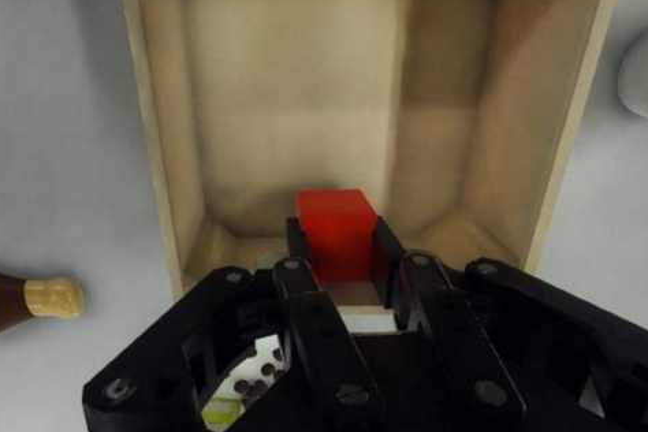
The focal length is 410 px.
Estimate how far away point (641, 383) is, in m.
0.081
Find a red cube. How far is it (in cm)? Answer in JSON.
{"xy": [331, 211], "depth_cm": 15.6}
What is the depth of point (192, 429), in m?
0.084
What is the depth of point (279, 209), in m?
0.198
